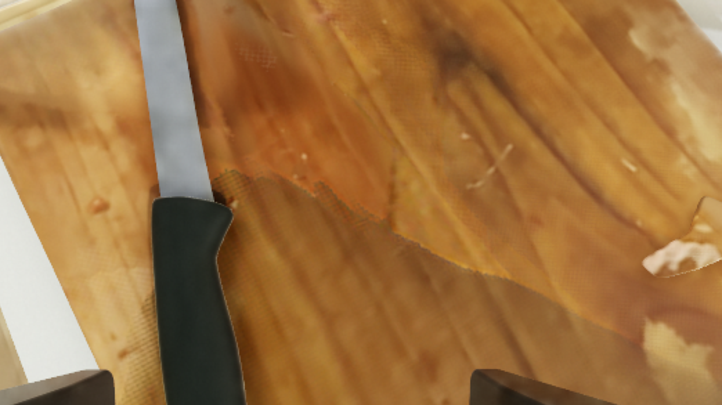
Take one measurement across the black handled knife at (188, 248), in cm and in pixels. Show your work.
Physical size: about 2.6 cm
Opposite edges: (152, 252), (219, 246)
Size in pixels = sqrt((219 - 152)^2 + (252 - 246)^2) = 67 px
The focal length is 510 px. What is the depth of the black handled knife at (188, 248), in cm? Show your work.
Depth = focal length * physical size / size in pixels = 510 * 2.6 / 67 = 19.8 cm
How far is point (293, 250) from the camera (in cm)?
21.0
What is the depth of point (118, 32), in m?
0.231
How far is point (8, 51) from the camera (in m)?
0.228
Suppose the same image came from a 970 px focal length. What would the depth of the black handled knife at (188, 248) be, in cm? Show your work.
Depth = focal length * physical size / size in pixels = 970 * 2.6 / 67 = 37.6 cm
